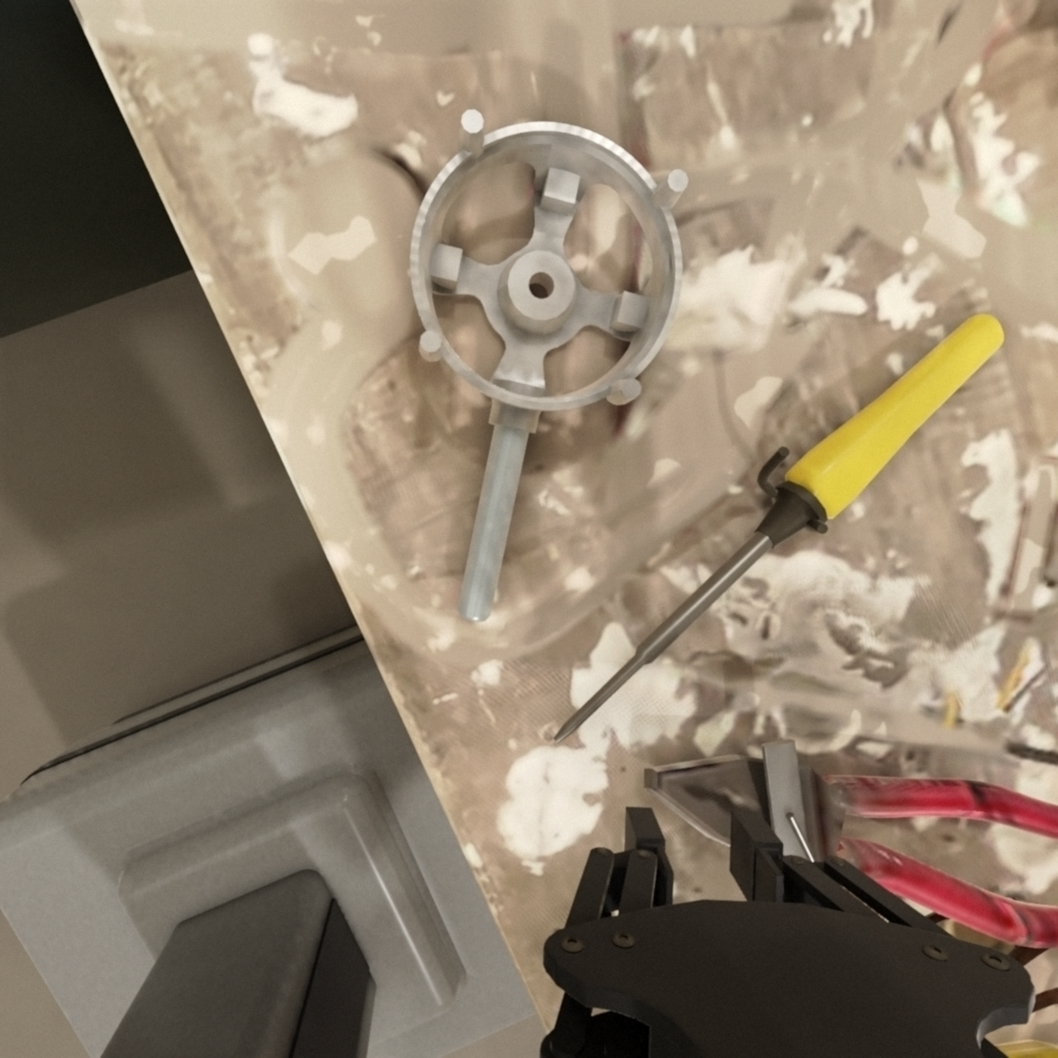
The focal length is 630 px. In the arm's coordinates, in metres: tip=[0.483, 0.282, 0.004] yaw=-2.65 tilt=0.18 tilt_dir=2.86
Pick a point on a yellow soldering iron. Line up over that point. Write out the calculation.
Yellow soldering iron: pixel (876, 441)
Where the gripper would land: (634, 746)
Gap right in the picture ≈ 0.076 m
Gap up in the picture ≈ 0.120 m
Picture right, in the arm's axes = (cos(yaw), sin(yaw)) = (cos(-2.65), sin(-2.65)) = (-0.882, -0.472)
Picture up, in the arm's axes = (-sin(yaw), cos(yaw)) = (0.472, -0.882)
Move = gap right · picture right + gap up · picture up = 0.076 · (-0.882, -0.472) + 0.120 · (0.472, -0.882) = (-0.010, -0.142) m
New position = tip + move = (0.483, 0.282) + (-0.010, -0.142) = (0.473, 0.140) m
Distance to move = √((-0.010)² + (-0.142)²) = 0.142 m
Lined up already (within 0.02 m)? 0.142 ≥ 0.02, so no
